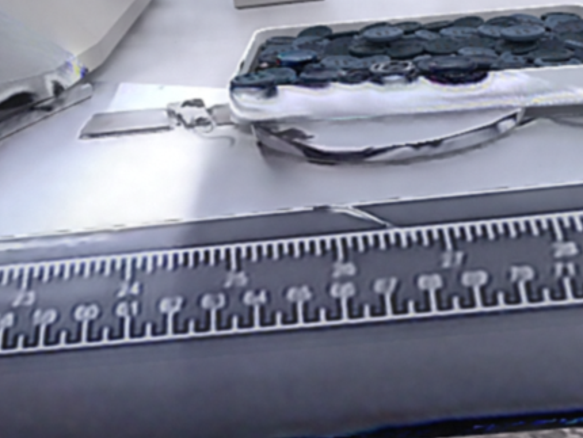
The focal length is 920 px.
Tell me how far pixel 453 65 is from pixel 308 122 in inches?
1.88

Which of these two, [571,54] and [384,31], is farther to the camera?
[384,31]

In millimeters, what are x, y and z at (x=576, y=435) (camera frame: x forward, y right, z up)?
(1308, 396, -301)

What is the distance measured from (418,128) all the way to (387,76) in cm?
1.8

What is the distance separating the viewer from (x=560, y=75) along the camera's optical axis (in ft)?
0.909

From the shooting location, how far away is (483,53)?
0.311 meters

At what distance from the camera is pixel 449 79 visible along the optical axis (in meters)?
0.280

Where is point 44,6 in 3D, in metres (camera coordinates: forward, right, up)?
(0.366, -0.101, 0.087)

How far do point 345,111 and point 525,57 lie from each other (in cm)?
6.3

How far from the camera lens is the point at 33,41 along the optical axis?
33.9 centimetres

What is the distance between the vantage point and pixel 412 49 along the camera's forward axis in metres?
0.320

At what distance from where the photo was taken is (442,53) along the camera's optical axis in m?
0.313

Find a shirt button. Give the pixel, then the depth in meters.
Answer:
[296, 57], 0.308 meters

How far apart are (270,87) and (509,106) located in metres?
0.073

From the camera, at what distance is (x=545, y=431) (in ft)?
4.334

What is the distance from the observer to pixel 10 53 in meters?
0.322
